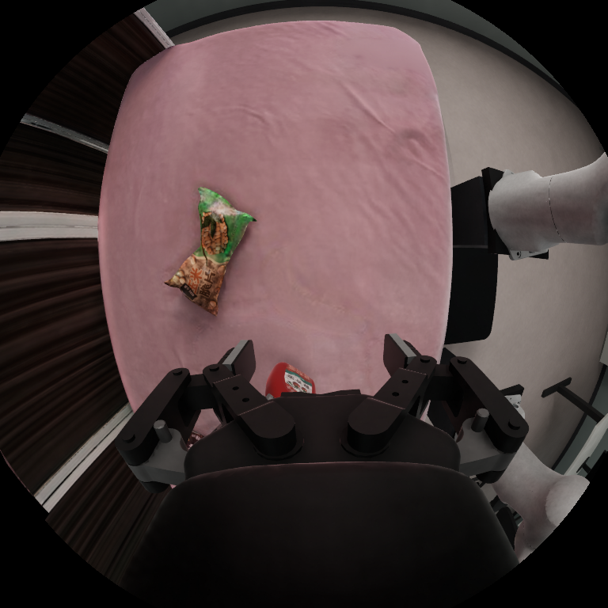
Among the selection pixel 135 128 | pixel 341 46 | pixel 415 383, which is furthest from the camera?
pixel 135 128

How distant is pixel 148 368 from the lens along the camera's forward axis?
43.1cm

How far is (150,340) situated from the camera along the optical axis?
414mm

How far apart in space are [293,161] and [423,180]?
0.739ft

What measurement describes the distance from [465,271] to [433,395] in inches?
41.91

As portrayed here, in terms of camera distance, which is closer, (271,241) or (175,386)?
(175,386)

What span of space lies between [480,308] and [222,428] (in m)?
1.237

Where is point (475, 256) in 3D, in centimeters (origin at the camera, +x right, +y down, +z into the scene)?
(80.1, -22.4, 86.7)

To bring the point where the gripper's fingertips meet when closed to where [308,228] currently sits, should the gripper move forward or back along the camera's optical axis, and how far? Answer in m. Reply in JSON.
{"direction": "forward", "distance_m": 0.203}

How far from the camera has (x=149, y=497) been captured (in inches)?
20.09

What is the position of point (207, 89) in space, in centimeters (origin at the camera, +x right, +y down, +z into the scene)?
(-19.5, -43.1, 29.7)

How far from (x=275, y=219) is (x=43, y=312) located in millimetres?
549

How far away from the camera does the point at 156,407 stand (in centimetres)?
7.1

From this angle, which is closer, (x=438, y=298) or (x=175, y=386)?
(x=175, y=386)

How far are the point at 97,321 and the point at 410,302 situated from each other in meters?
0.739

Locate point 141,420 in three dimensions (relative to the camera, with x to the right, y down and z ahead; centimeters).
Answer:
(-5.8, 4.2, 6.2)

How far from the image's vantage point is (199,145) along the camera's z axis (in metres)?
0.327

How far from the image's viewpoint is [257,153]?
329mm

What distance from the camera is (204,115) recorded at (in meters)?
0.312

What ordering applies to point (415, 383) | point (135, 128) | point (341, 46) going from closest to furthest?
point (415, 383)
point (341, 46)
point (135, 128)

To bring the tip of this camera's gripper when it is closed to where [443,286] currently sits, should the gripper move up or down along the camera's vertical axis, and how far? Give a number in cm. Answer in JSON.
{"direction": "up", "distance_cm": 6.1}

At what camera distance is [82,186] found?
36.9 cm

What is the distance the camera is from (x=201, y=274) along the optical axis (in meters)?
0.341

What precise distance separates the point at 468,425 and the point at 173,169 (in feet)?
1.660

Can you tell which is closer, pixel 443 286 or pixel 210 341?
pixel 443 286

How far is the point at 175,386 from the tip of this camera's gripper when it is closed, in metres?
0.094

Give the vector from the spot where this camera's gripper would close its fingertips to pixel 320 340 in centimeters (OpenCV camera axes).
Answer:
(1.8, 3.4, 24.4)
